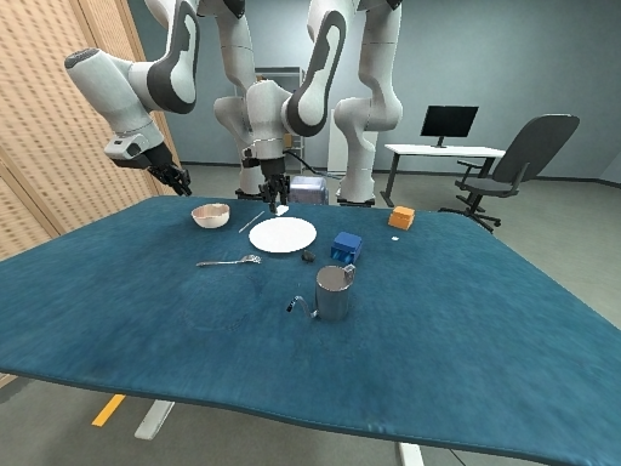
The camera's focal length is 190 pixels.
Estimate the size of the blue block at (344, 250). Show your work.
Actual size: about 8.0 cm
Edges: (341, 261), (350, 234)
Apparent size = sqrt((350 - 341)^2 + (261 - 234)^2) = 28 px
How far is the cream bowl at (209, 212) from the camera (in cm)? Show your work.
Actual size: about 12.5 cm
Edges: (193, 216), (229, 216)
Apparent size = 229 - 193 = 36 px
Distance from the camera = focal length * actual size / apparent size = 190 * 12.5 / 36 = 66.0 cm
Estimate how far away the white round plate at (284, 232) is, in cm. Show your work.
Actual size: about 20.4 cm
Edges: (249, 234), (315, 234)
Apparent size = 315 - 249 = 66 px
Distance from the camera = focal length * actual size / apparent size = 190 * 20.4 / 66 = 58.7 cm
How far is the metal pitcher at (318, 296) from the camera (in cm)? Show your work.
Actual size: about 9.2 cm
Edges: (315, 315), (325, 267)
Apparent size = sqrt((325 - 315)^2 + (315 - 267)^2) = 49 px
Distance from the camera = focal length * actual size / apparent size = 190 * 9.2 / 49 = 35.7 cm
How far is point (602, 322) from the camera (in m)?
0.37
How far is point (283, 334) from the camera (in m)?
0.34
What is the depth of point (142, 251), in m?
0.53
